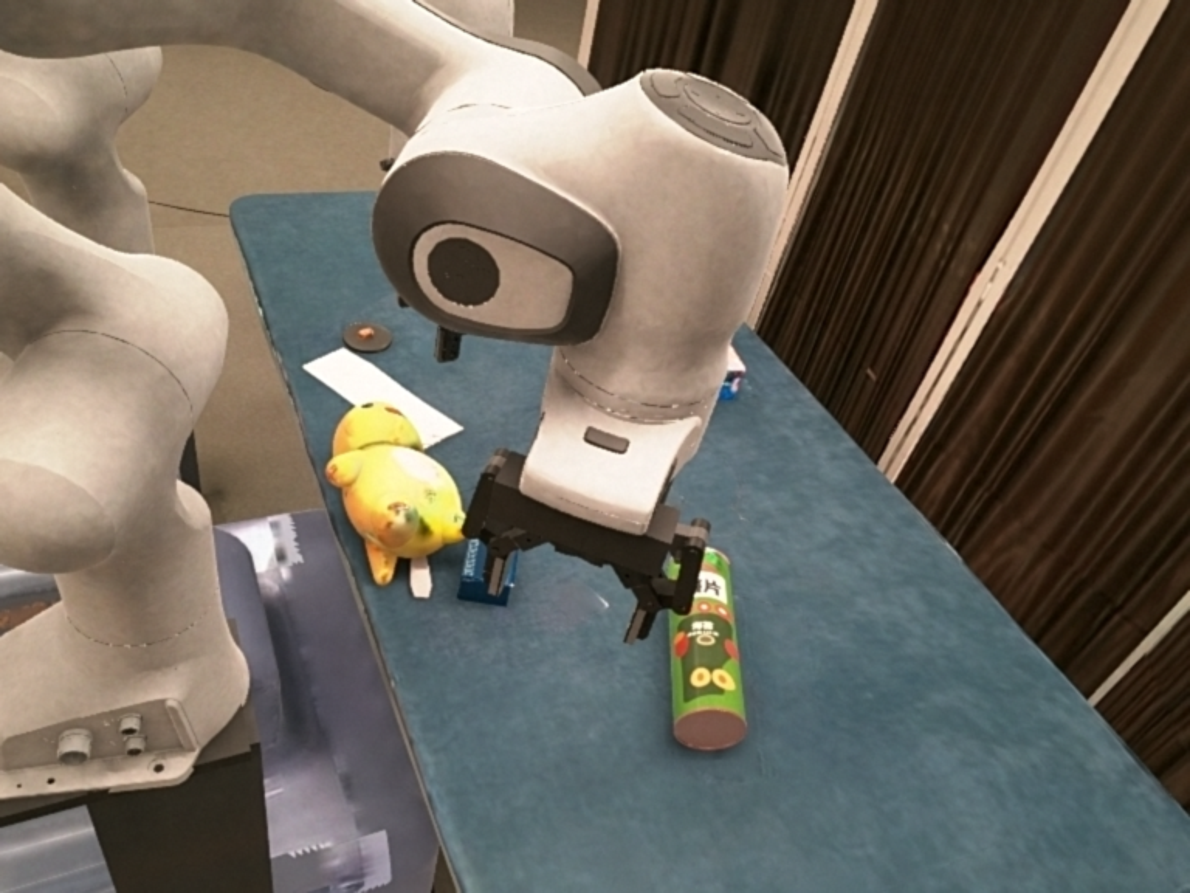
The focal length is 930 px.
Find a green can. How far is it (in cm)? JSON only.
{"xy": [711, 723], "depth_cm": 86.6}
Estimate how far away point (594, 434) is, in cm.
44.0
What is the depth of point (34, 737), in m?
0.720
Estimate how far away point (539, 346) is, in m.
1.330
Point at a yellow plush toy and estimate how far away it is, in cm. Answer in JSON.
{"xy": [423, 498], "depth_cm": 94.0}
